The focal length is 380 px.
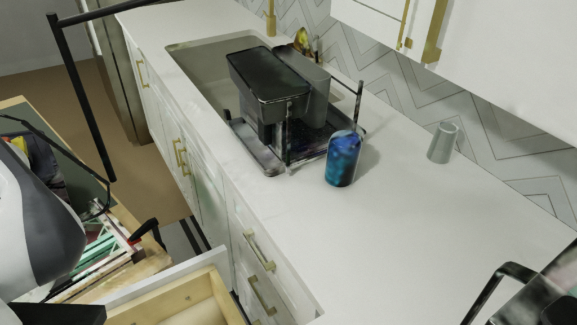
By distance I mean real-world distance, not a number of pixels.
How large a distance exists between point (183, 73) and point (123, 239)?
2.322ft

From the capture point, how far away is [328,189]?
1007mm

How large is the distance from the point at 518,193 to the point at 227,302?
31.35 inches

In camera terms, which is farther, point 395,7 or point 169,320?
point 169,320

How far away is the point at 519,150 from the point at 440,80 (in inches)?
11.46

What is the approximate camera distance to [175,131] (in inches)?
64.89

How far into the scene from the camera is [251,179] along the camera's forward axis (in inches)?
40.56

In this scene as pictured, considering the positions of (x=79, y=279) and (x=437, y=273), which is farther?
(x=79, y=279)

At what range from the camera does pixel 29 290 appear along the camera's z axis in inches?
15.52

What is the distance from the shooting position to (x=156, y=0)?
920 millimetres

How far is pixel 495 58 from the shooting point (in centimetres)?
62.2

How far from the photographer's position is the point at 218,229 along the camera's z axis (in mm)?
1538

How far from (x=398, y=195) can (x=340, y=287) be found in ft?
1.067

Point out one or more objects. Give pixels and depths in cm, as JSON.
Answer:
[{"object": "cabinet door", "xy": [172, 146], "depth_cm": 189.0}, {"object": "tumbler", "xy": [441, 143], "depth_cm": 105.6}, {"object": "blue cylinder", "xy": [344, 164], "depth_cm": 96.1}]

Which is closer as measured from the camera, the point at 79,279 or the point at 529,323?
the point at 529,323

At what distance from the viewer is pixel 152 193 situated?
2269 mm

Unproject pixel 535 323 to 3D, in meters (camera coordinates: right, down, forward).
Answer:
(0.251, 0.164, 0.387)

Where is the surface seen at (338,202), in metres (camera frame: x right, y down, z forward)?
(0.127, 0.101, 0.971)
